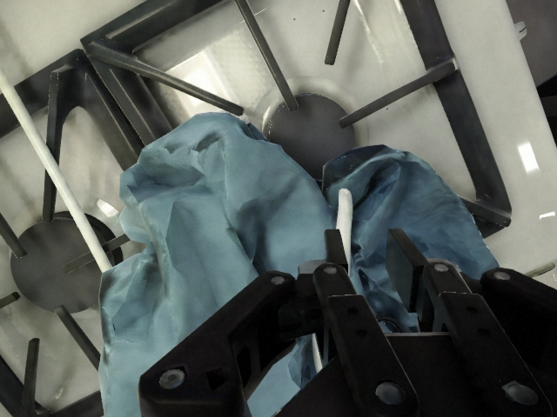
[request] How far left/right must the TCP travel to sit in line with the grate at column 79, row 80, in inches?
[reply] Left 7.2 inches
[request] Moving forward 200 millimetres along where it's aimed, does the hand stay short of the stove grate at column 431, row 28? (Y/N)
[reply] N
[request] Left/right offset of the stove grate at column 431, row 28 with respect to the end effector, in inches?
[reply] Right 2.4 inches
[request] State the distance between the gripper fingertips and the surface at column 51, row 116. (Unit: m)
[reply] 0.220 metres
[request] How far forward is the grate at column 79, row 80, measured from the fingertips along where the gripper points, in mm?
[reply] 110 millimetres
